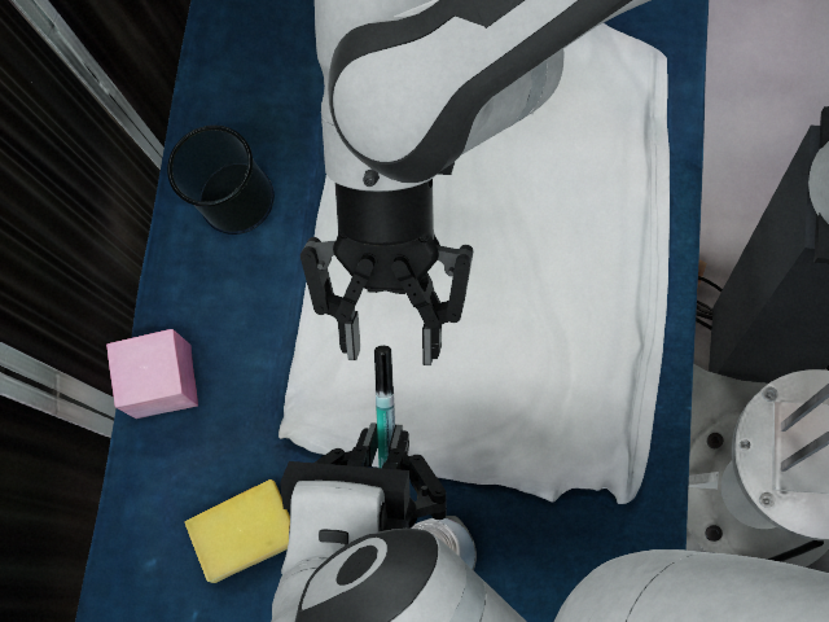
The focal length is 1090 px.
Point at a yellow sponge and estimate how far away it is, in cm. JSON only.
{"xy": [220, 537], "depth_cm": 109.8}
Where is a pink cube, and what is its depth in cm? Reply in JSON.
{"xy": [153, 369], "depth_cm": 111.1}
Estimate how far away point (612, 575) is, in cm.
48.8
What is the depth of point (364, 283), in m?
0.865
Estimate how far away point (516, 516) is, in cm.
109.8
